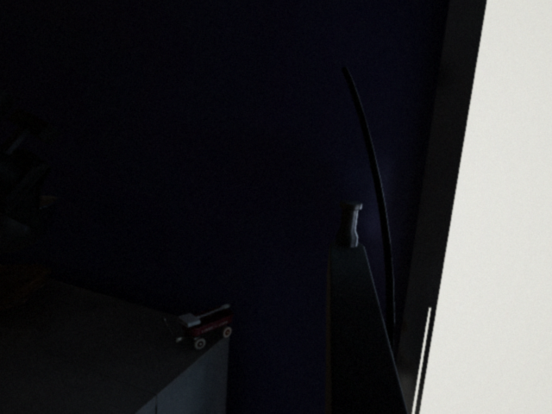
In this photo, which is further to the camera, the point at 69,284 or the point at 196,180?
the point at 69,284

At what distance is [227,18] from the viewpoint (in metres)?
0.790

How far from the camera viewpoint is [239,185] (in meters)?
0.841

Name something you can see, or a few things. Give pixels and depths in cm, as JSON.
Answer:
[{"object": "red toy wagon", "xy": [210, 319], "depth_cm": 84.3}, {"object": "brown wooden tray", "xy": [3, 286], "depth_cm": 92.8}]

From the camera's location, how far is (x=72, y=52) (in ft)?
3.076

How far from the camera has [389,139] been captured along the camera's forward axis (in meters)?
0.719

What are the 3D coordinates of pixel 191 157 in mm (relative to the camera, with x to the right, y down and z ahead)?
(-168, -99, 871)

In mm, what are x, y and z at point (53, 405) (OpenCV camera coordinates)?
(-316, 282, 621)

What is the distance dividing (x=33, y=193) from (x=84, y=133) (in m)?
0.287

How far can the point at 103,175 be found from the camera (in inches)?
37.98

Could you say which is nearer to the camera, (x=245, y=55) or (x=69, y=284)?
(x=245, y=55)

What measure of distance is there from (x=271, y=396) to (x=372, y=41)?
2.332 feet

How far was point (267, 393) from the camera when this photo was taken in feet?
2.962

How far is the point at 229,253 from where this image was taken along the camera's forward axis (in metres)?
0.877

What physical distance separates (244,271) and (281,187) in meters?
0.191

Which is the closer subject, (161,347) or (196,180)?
(161,347)

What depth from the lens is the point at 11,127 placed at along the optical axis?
1045 millimetres

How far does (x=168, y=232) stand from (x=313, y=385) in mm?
432
